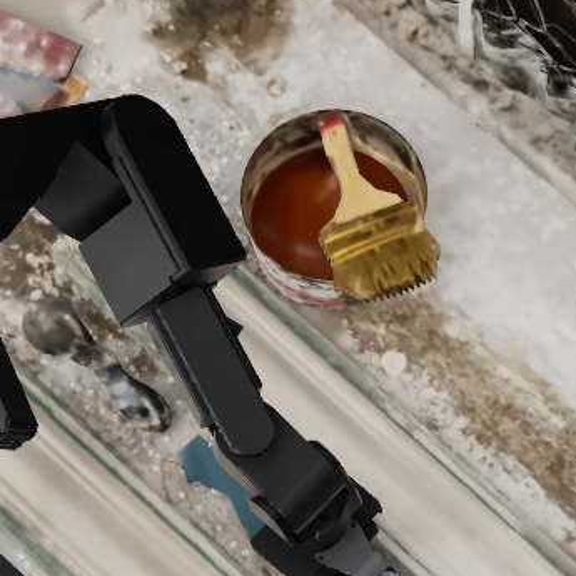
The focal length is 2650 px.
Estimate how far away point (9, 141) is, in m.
2.107
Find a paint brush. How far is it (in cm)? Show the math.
Pixel: (361, 257)
Edge pixels: (343, 122), (395, 296)
Size in pixels = √((395 − 343)² + (296 − 122)²) = 182 px
Actual size ≈ 17.4 cm
Depth = focal length × actual size ÷ size in pixels = 2650 × 17.4 ÷ 182 = 253.4 cm
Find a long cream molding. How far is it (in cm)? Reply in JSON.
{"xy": [112, 543], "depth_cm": 237.0}
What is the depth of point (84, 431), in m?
2.406
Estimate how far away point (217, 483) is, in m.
2.406
